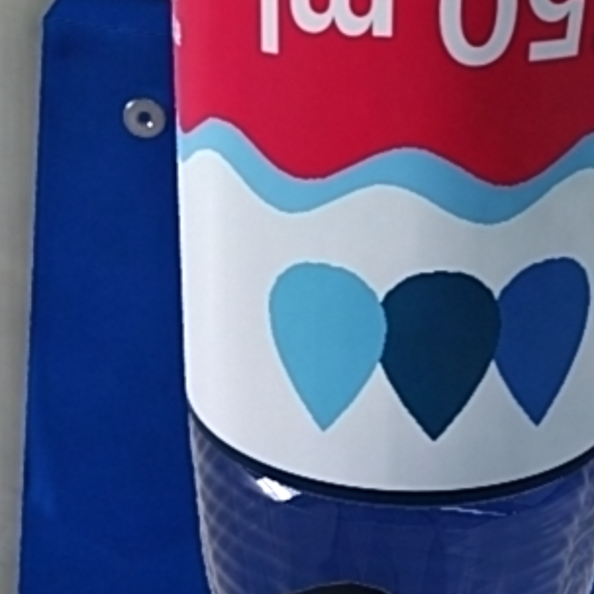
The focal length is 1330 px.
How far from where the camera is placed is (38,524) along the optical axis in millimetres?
262

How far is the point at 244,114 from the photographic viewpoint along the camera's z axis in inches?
6.09

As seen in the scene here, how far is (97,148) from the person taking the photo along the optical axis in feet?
0.71

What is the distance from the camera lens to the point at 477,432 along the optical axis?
0.16 metres

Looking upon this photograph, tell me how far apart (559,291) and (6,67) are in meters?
0.12

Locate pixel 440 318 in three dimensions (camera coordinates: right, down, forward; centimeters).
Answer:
(1.7, 0.2, 15.6)

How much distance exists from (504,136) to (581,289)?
2.5 cm

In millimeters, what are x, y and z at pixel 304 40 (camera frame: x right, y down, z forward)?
(1, -28, 146)

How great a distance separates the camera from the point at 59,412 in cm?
24.7

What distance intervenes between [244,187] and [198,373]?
0.105 feet

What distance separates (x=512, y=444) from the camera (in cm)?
16.5

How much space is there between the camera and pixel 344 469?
16.6 cm

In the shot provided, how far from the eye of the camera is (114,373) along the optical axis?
24.2cm

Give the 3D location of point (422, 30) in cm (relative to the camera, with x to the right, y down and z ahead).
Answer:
(1.4, -2.9, 14.2)

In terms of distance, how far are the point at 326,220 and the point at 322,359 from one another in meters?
0.02

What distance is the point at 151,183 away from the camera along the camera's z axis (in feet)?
0.72
